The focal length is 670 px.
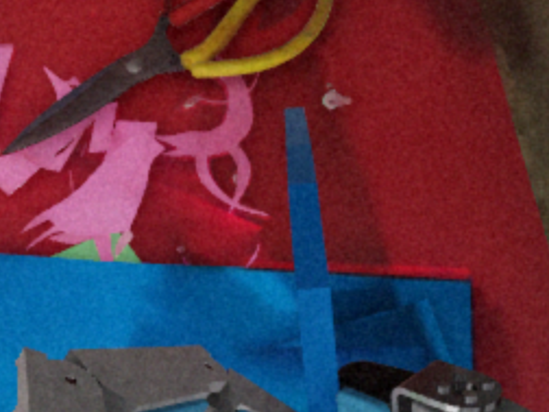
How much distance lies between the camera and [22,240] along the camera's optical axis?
0.346m

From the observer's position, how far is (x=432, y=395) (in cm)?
17.3

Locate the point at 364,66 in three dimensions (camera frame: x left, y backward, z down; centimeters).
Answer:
(-5.0, -37.4, -7.6)

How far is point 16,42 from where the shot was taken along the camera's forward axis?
0.389 meters

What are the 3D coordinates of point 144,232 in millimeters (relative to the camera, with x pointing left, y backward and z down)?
(67, -345, 14)

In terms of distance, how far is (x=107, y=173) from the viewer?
0.354 metres

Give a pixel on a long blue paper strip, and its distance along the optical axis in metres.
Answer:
(297, 147), 0.268 metres

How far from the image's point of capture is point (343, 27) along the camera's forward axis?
0.383 metres

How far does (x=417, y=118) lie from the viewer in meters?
0.362

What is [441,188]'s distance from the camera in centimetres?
34.7

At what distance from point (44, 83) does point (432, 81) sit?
8.48 inches

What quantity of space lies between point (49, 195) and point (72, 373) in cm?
22.4

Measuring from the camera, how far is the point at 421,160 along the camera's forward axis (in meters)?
0.353
